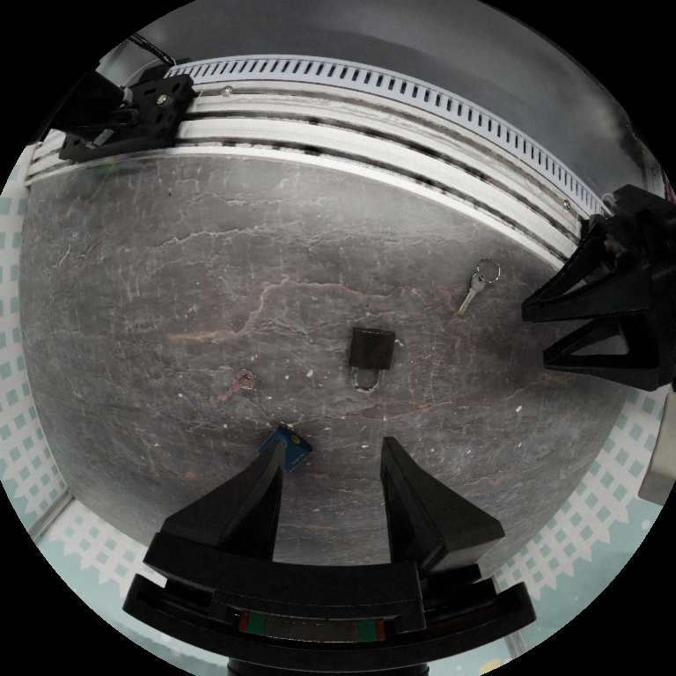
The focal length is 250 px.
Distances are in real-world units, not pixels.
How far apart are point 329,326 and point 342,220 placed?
3.19 inches

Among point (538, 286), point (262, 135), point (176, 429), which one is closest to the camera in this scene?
point (262, 135)

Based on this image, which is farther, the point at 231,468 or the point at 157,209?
the point at 231,468

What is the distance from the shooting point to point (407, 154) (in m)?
0.159

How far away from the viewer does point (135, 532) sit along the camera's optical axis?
11.56 inches

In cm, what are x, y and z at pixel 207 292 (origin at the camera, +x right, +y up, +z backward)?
(-10.5, 3.7, -18.3)

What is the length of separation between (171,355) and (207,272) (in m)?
0.085

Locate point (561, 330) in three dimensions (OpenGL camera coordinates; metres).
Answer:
(0.238, 0.008, -0.196)

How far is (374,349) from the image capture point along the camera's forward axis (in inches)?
7.17

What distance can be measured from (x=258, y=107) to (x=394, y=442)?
0.266 meters

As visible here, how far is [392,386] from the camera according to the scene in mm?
205

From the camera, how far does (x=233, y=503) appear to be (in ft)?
0.203

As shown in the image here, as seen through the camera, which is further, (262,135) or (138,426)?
(138,426)

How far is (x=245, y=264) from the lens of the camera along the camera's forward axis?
0.585ft

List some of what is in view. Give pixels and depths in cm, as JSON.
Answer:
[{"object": "key", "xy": [240, 376], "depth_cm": 19.8}, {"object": "black padlock", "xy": [365, 356], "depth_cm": 18.4}]

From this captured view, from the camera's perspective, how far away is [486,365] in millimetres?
203

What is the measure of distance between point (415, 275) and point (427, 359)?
0.228 ft

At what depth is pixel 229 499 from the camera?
6.4 cm
